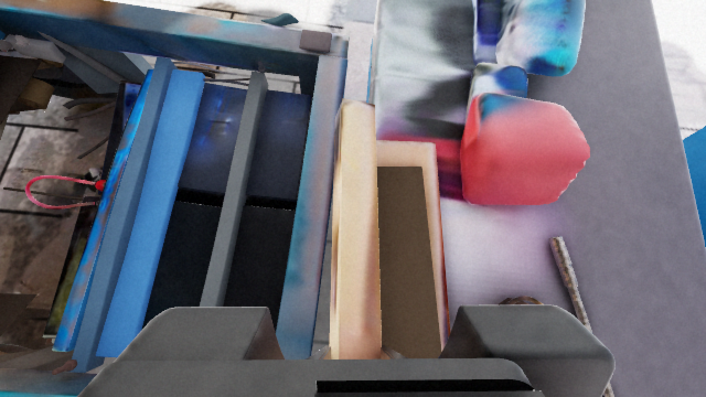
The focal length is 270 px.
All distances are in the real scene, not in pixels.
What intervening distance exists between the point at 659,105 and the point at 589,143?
109 mm

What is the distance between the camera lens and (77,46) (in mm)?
519

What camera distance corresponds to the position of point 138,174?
0.456m

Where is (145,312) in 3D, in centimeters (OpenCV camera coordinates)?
(-33.6, 18.4, 43.5)

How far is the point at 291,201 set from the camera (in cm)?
51.2

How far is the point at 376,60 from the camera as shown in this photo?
11.77 inches

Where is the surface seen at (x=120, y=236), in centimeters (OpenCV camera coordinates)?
(-36.9, 6.0, 42.8)

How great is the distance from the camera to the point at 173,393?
0.108ft

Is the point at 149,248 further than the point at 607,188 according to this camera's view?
Yes

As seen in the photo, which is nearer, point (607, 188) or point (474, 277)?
point (474, 277)

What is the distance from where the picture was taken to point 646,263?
10.28 inches

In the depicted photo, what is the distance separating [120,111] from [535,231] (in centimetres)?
71.0

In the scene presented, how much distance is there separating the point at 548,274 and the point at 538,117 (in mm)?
143

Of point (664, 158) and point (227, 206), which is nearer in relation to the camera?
point (664, 158)

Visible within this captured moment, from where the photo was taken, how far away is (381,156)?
0.244m

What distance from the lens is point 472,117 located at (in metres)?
0.259

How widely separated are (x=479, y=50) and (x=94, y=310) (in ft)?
2.083
